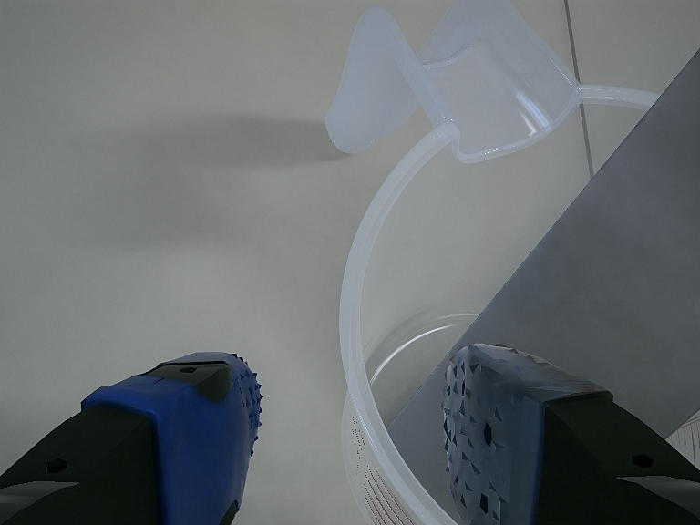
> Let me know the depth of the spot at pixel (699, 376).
153 millimetres
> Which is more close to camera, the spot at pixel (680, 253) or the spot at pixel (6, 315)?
The spot at pixel (680, 253)
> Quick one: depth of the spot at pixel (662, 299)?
153 millimetres
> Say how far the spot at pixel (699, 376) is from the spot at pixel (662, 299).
16 millimetres
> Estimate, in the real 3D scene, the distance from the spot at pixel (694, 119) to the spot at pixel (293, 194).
115 millimetres
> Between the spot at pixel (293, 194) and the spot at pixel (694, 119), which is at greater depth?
The spot at pixel (293, 194)
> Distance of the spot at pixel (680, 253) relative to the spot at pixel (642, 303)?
12 millimetres
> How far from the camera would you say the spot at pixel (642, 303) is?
155 millimetres
